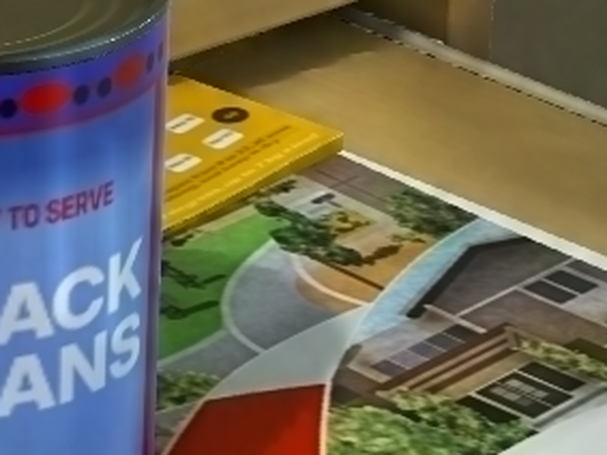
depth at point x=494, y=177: 68.7 centimeters.
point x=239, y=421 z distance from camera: 56.5 centimeters.
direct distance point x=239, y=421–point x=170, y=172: 10.9 centimeters.
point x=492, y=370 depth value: 58.9 centimeters.
